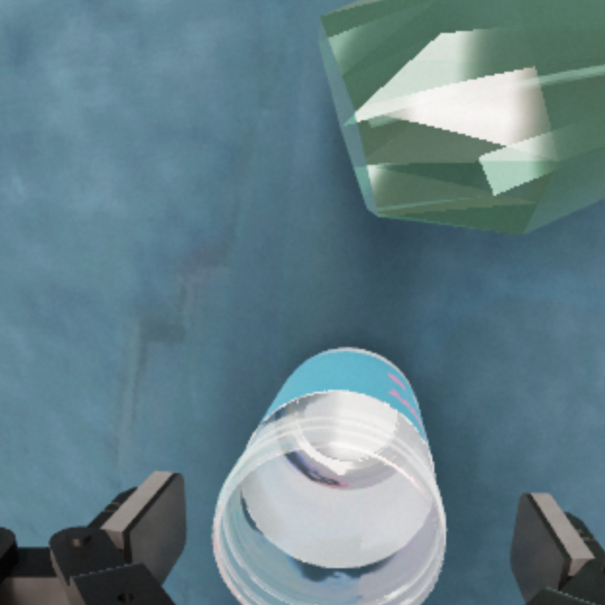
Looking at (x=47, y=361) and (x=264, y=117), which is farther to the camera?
(x=47, y=361)

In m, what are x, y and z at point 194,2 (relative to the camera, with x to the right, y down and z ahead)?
(-0.045, -0.123, 0.218)

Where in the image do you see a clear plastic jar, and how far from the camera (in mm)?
(334, 522), 189 mm

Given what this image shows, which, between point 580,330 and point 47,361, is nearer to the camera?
point 580,330

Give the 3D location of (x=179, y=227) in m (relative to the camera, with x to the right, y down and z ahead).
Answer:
(-0.048, -0.030, 0.228)

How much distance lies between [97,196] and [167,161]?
33 millimetres

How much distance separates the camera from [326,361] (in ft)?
0.65

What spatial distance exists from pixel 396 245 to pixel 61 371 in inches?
5.94

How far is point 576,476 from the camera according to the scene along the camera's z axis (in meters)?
0.22

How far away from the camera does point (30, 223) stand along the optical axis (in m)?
0.24

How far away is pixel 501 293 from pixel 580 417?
0.202 feet

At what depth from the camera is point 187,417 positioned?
0.774ft

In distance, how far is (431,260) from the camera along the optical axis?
21.8 centimetres

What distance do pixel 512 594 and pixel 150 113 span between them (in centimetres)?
25.8

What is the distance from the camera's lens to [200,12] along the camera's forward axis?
218 mm

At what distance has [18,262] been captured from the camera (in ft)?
0.78

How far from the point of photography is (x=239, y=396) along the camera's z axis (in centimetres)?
23.2
